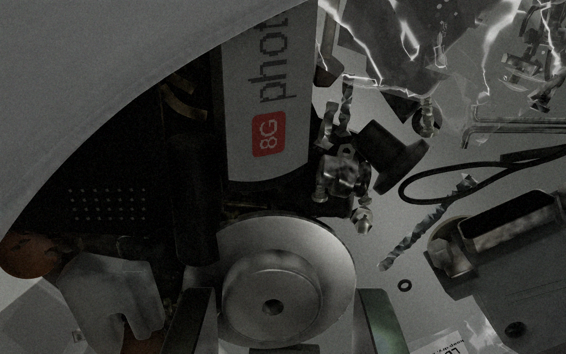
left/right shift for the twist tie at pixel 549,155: right: 6.4 cm
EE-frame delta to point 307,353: right: 0.6 cm, down: 2.1 cm, forward: 1.2 cm
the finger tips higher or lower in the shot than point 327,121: lower
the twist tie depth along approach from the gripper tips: 1.4 cm
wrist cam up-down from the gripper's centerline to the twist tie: up: 3.7 cm
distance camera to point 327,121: 9.9 cm
